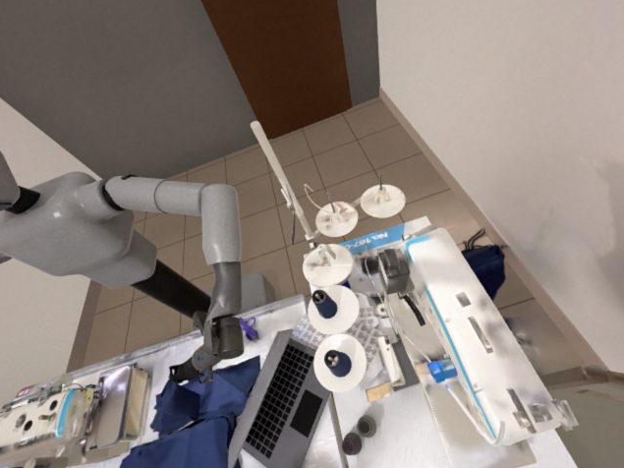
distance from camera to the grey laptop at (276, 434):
30 in
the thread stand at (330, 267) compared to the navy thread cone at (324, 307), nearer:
the navy thread cone
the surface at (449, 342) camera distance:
22 in
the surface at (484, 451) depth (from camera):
23 in
